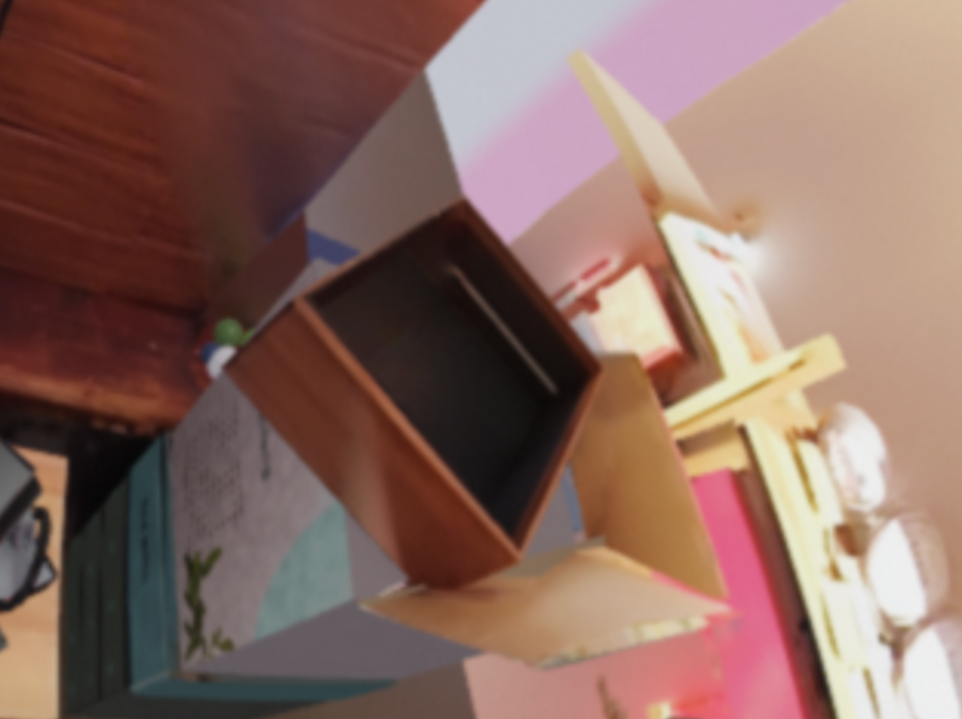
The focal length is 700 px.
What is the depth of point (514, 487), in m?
0.621
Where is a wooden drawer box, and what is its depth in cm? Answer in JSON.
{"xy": [410, 440], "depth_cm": 48.0}
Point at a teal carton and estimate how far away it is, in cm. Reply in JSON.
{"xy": [145, 637], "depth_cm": 79.2}
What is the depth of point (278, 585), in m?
0.607
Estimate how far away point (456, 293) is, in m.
0.760
